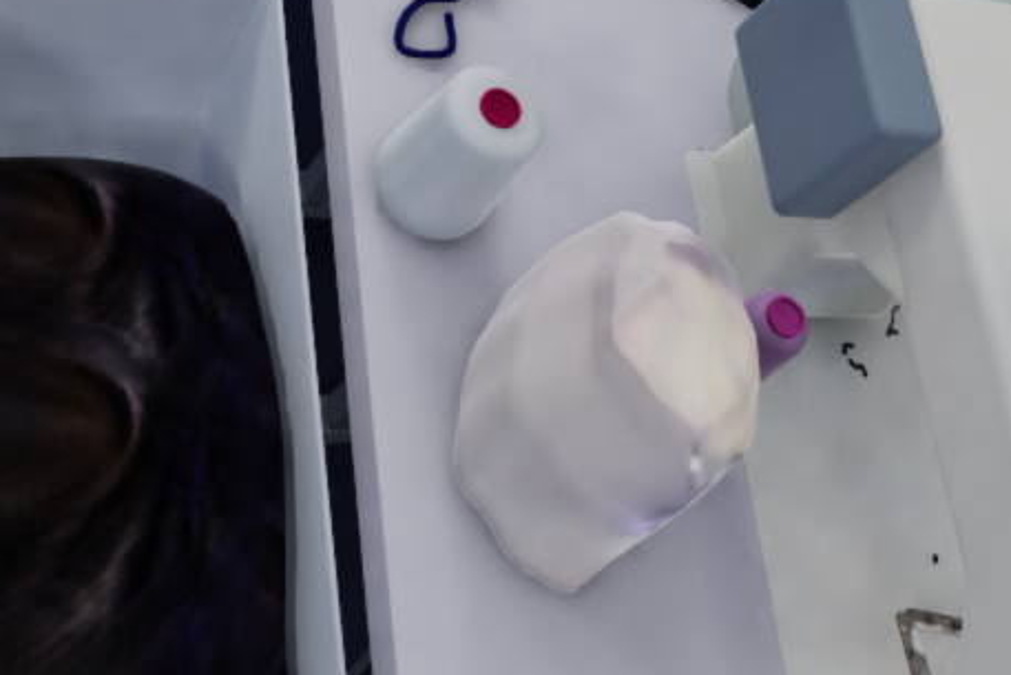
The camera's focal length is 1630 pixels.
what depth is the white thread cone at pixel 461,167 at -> Its depth is about 96.0 centimeters.
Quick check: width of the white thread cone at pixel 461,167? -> Close to 7.3 centimeters.
